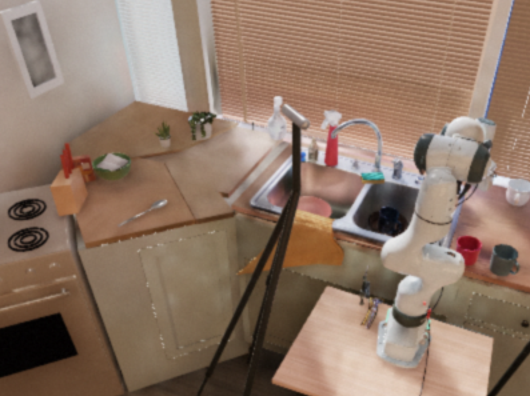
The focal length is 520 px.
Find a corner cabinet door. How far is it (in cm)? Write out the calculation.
Position in the image: (176, 296)
Edge pixels: (152, 304), (230, 285)
Size in pixels = √((230 - 152)² + (304 - 285)²) = 80 px
True size ≈ 34.5 cm
Depth = focal length × true size / size in pixels = 520 × 34.5 / 80 = 224.2 cm
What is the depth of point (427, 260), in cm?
153.6
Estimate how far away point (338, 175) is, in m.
2.39
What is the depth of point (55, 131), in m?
2.33
